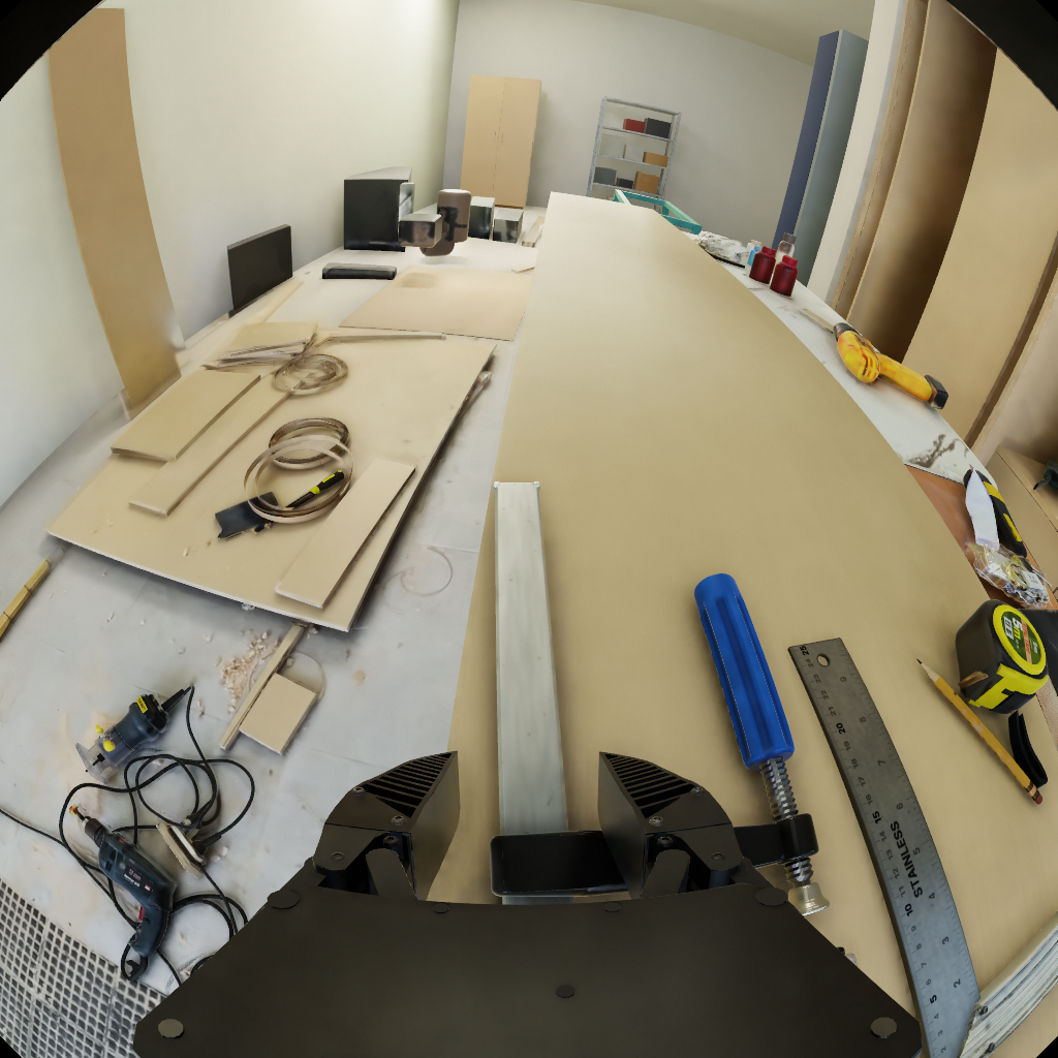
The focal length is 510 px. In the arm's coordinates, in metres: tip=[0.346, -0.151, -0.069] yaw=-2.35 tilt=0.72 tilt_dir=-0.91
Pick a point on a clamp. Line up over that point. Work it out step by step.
Clamp: pixel (525, 756)
Spot straight below the gripper: (526, 787)
Error right in the picture ≈ -0.001 m
Error up in the picture ≈ 0.013 m
Picture right, in the arm's axes = (cos(yaw), sin(yaw)) = (cos(-2.35), sin(-2.35)) = (-0.703, -0.711)
Picture up, in the arm's axes = (-sin(yaw), cos(yaw)) = (0.711, -0.703)
Move = error right × picture right + error up × picture up = -0.001 × (-0.703, -0.711) + 0.013 × (0.711, -0.703) = (0.010, -0.008) m
New position = tip + move = (0.346, -0.151) + (0.010, -0.008) = (0.356, -0.159) m
Length of the move = √(0.010² + (-0.008)²) = 0.013 m
Already lined up (within 0.02 m)? 0.013 < 0.02, so yes
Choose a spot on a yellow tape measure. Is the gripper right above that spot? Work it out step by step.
Yellow tape measure: pixel (998, 675)
Spot straight below the gripper: (526, 787)
Error right in the picture ≈ 0.270 m
Error up in the picture ≈ 0.026 m
Picture right, in the arm's axes = (cos(yaw), sin(yaw)) = (cos(-2.35), sin(-2.35)) = (-0.703, -0.711)
Picture up, in the arm's axes = (-sin(yaw), cos(yaw)) = (0.711, -0.703)
Move = error right × picture right + error up × picture up = 0.270 × (-0.703, -0.711) + 0.026 × (0.711, -0.703) = (-0.171, -0.210) m
New position = tip + move = (0.346, -0.151) + (-0.171, -0.210) = (0.175, -0.361) m
Length of the move = √((-0.171)² + (-0.210)²) = 0.271 m
Lined up (within 0.02 m)? 0.271 ≥ 0.02, so no
